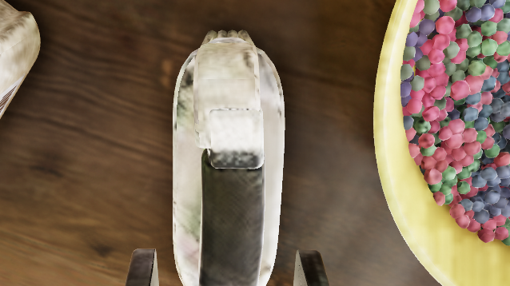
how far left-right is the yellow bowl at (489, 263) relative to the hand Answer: 9.3 cm to the right
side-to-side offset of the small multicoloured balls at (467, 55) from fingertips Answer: 7.9 cm to the right
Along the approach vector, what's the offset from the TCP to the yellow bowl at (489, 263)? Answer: 2.9 cm
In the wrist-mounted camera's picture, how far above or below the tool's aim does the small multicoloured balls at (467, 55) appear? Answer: 5.1 cm up
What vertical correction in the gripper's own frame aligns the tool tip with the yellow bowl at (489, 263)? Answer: 1.7 cm down
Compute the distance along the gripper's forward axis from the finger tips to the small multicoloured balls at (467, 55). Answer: 4.9 cm
